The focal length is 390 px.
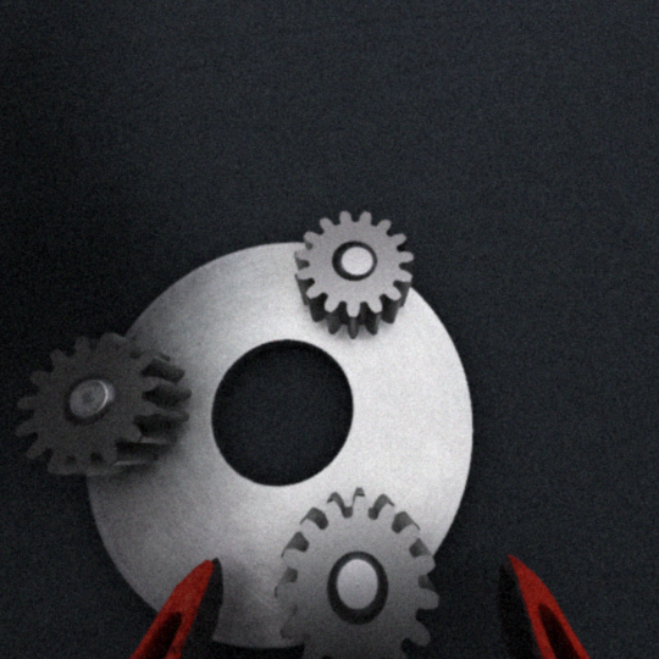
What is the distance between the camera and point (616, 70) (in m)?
0.196

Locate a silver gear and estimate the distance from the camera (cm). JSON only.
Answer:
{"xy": [389, 632], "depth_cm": 10.4}

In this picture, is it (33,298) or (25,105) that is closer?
(33,298)

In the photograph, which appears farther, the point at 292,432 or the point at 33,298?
the point at 33,298

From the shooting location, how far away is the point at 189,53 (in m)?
0.216

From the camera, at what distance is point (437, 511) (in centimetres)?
13.3

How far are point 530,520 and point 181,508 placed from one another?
0.119 m

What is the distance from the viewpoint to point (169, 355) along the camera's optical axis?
0.508ft

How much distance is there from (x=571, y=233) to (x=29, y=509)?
0.240 m

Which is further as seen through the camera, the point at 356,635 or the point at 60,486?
the point at 60,486

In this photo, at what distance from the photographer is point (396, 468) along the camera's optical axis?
5.43 inches

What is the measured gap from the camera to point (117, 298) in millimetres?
173

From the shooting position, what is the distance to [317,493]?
138mm

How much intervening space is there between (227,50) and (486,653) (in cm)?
29.5

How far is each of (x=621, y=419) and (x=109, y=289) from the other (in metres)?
0.214

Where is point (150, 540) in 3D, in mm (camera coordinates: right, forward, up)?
(-56, 137, -66)

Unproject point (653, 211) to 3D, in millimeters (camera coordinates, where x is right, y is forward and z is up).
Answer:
(154, 169, 56)

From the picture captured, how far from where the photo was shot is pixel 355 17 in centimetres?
21.9
